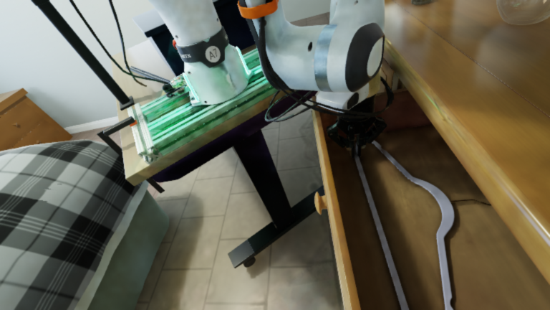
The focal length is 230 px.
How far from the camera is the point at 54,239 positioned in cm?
72.5

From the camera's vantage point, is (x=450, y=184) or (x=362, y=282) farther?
(x=450, y=184)

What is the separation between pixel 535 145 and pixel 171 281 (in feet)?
4.42

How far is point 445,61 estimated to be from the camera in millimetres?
359

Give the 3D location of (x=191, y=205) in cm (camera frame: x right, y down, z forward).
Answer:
(-52.5, 31.8, 144.0)

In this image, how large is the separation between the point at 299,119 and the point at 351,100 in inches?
54.35

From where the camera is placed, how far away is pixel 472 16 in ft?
1.43

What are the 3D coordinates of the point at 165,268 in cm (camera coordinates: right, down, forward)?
(-56.8, 58.6, 119.0)

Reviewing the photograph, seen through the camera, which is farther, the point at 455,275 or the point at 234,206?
the point at 234,206

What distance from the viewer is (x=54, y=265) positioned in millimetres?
697

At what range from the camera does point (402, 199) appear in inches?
18.89

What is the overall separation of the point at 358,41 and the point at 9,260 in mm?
1011

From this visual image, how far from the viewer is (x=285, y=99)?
650 millimetres

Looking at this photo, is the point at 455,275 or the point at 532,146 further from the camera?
the point at 455,275

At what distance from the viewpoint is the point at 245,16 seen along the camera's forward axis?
301mm

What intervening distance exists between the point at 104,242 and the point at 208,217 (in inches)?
21.64

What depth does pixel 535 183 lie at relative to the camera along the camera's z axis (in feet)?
0.67
